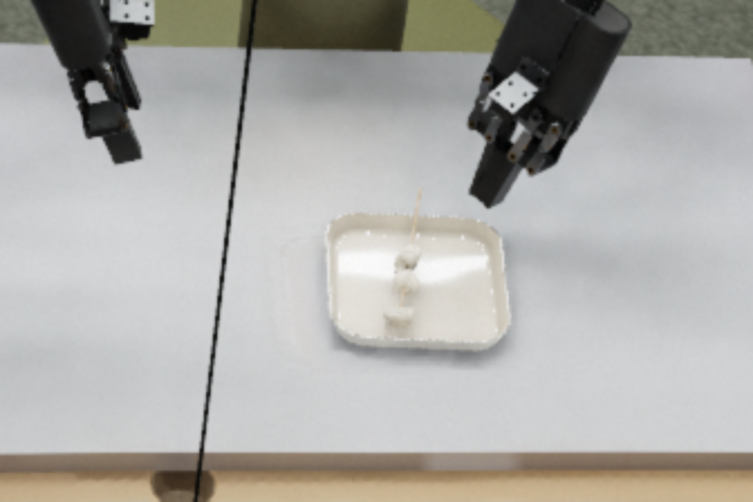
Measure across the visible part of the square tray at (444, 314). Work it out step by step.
Physical size ≈ 15.1 cm
Edges: (327, 281), (505, 281)
Size in the image = 505 - 327 = 178 px
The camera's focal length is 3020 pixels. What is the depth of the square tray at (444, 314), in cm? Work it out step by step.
Distance = focal length × physical size / size in the image = 3020 × 15.1 / 178 = 256.2 cm
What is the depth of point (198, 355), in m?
2.45
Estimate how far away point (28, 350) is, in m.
2.43
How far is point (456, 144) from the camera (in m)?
2.69
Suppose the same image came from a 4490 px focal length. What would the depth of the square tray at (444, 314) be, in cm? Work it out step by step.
Distance = focal length × physical size / size in the image = 4490 × 15.1 / 178 = 380.9 cm
